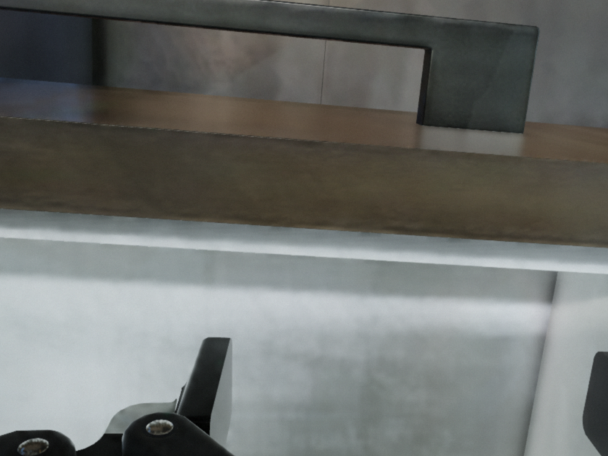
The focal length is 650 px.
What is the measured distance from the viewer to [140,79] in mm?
929

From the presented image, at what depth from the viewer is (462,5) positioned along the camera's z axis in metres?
0.922

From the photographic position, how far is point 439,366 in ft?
0.895

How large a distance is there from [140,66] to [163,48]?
43 mm

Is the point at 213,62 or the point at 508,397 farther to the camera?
the point at 213,62

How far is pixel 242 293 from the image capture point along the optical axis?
0.261 meters

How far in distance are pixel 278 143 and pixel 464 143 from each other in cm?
5.1

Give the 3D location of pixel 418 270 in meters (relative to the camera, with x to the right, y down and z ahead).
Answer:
(0.046, 0.017, 0.262)

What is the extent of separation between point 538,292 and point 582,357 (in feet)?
0.115

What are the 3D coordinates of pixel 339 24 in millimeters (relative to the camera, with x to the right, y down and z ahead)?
(11, -63, 202)

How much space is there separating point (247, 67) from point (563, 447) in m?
0.771

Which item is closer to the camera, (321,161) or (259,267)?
(321,161)

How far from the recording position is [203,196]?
141 mm

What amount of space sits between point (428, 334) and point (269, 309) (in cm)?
6.7

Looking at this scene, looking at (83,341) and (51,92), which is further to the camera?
(83,341)

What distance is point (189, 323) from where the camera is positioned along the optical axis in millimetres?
262

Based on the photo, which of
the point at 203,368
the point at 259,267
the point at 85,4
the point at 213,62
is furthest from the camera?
the point at 213,62

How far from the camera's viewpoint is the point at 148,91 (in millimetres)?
270

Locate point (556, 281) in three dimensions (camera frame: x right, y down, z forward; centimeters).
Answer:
(10.4, 2.2, 26.6)

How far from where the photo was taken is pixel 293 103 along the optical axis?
10.72 inches

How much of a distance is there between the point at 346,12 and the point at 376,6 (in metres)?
0.761

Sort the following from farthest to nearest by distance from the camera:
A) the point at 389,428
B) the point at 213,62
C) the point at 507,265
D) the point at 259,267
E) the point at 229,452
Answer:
1. the point at 213,62
2. the point at 389,428
3. the point at 259,267
4. the point at 507,265
5. the point at 229,452

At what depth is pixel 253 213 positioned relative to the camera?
0.142 metres
